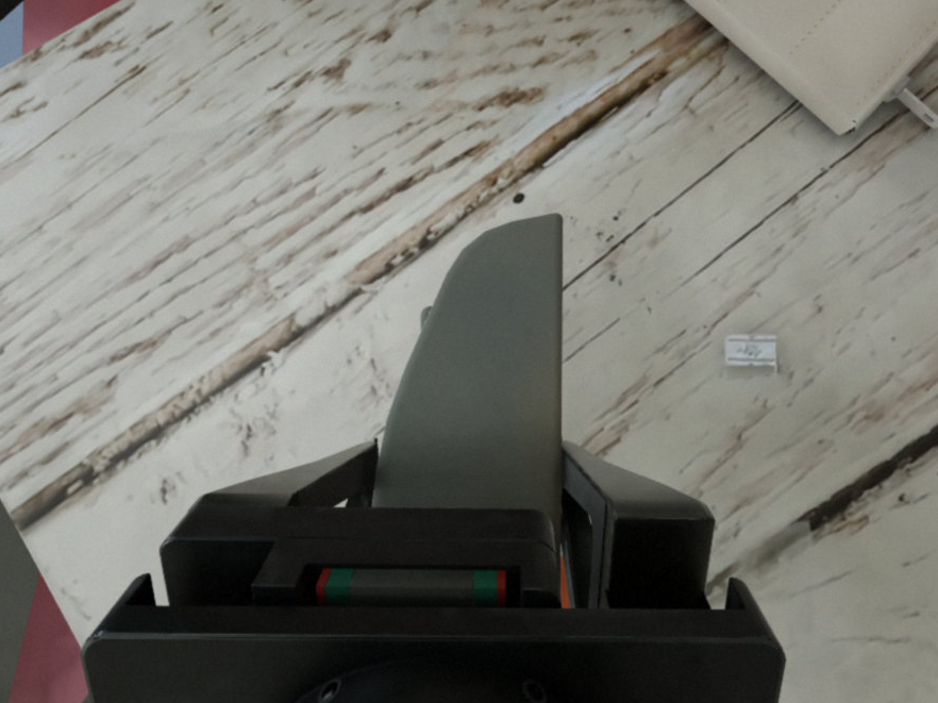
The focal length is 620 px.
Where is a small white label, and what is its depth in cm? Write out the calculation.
Position in the image: (754, 344)
Endpoints: (725, 349), (775, 349)
Size in pixels = 775 - 725 = 50 px
True size: about 2.1 cm
Distance from the camera = focal length * true size / size in pixels = 620 * 2.1 / 50 = 26.0 cm
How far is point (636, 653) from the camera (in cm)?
8.7
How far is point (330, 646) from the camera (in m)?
0.087
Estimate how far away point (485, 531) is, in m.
0.106
